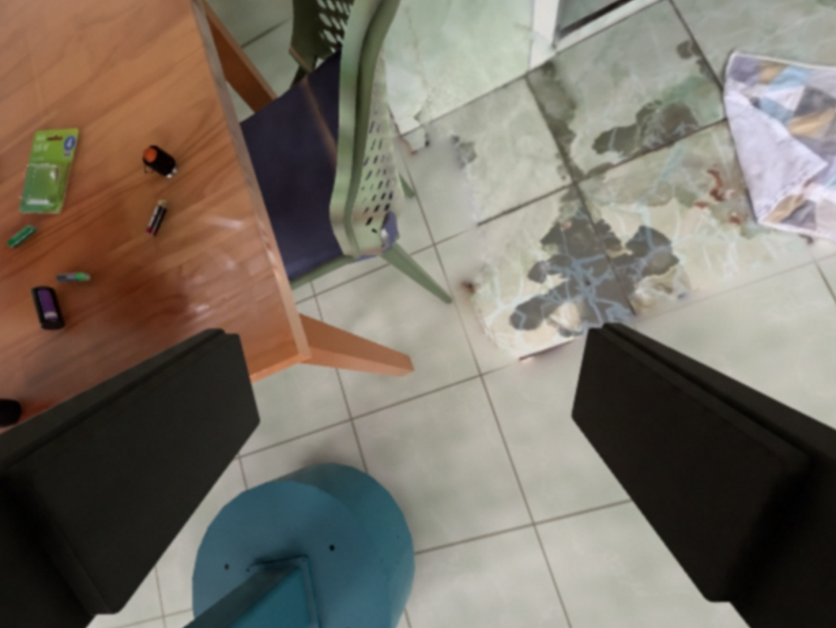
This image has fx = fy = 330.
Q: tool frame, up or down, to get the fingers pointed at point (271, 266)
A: down
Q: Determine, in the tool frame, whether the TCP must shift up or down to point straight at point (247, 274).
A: down
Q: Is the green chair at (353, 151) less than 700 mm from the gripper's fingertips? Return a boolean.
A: True
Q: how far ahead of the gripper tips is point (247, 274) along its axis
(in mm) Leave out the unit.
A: 313
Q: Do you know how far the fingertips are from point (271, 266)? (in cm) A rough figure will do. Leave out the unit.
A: 35
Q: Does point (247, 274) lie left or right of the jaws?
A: left
